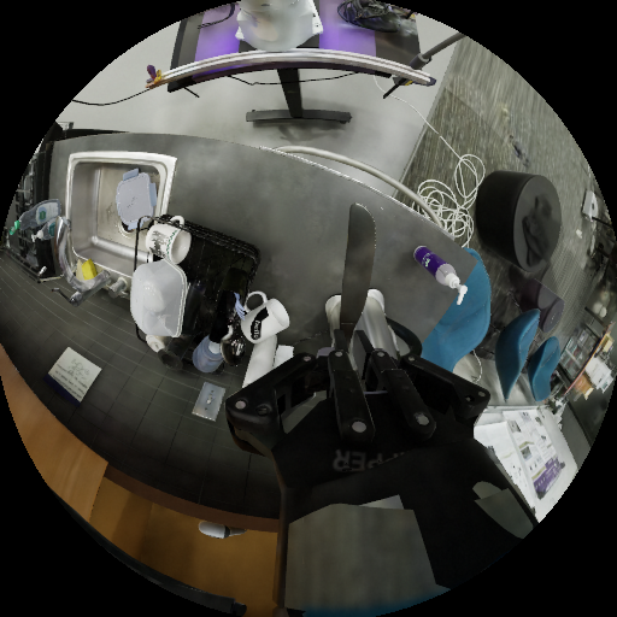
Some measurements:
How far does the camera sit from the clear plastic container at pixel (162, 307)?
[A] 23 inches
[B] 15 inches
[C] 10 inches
[B]
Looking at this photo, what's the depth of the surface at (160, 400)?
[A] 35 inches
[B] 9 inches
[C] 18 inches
[C]
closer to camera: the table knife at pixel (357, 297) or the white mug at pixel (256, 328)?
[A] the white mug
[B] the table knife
[B]
